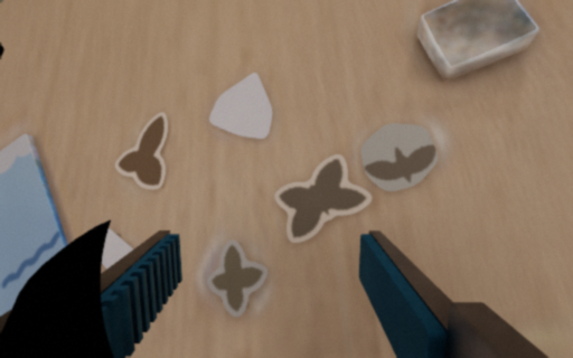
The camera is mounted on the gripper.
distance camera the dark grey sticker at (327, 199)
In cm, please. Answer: approx. 23.1 cm
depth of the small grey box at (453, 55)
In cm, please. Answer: approx. 22.3 cm
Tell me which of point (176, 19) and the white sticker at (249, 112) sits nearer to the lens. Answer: the white sticker at (249, 112)
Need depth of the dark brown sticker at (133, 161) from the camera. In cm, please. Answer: approx. 28.6 cm
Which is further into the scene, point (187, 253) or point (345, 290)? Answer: point (187, 253)
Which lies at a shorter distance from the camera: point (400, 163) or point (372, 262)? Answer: point (372, 262)
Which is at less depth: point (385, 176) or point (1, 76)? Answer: point (385, 176)
